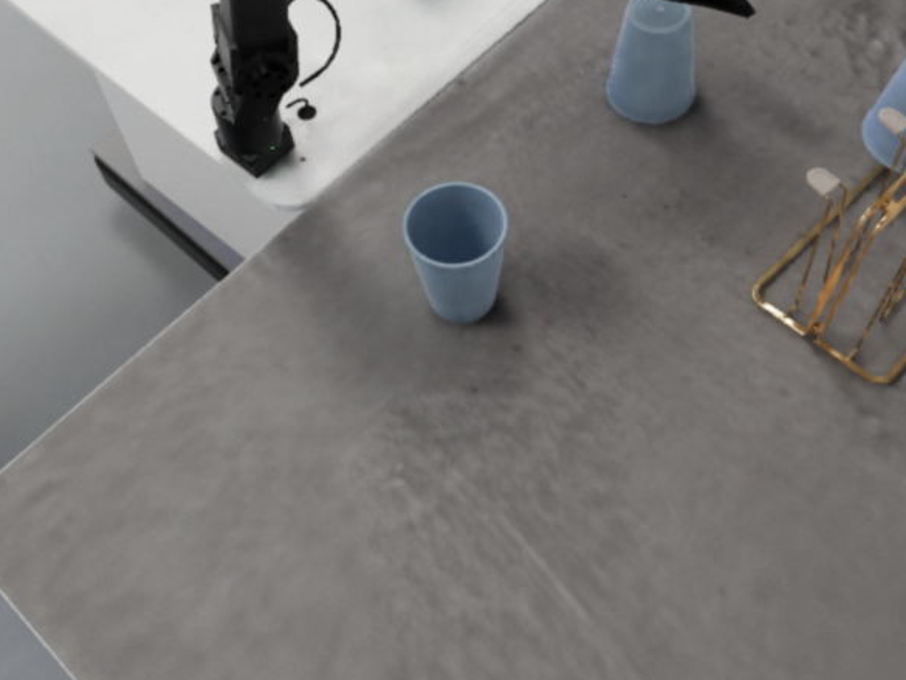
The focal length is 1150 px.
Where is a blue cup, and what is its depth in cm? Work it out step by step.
Position in the image: (652, 85)
Edge pixels: (616, 49), (693, 68)
Size in the image = √((693 - 616)² + (68 - 49)²) = 79 px
Actual size ≈ 7.3 cm
Depth = focal length · actual size / size in the image = 1150 · 7.3 / 79 = 106.3 cm
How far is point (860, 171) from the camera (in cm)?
103.6
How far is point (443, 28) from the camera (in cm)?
118.2
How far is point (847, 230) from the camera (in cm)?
100.3
